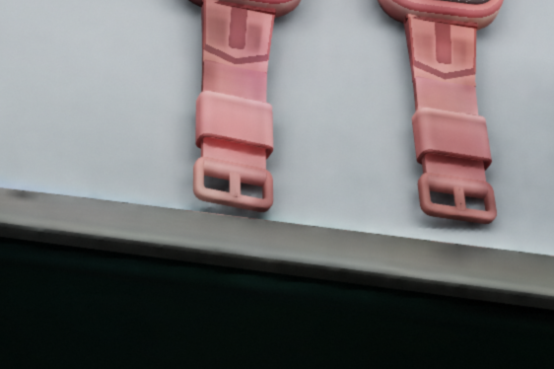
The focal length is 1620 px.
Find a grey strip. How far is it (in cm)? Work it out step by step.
Location: (196, 246)
Edge pixels: (247, 269), (254, 218)
Apparent size = √((254 − 247)² + (269 − 218)²) = 51 px
Physical size ≈ 1.6 cm
Distance from the camera = focal length × physical size ÷ apparent size = 1620 × 1.6 ÷ 51 = 50.8 cm
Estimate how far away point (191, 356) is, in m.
0.464
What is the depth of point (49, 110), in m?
0.512
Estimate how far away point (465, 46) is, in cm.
54.5
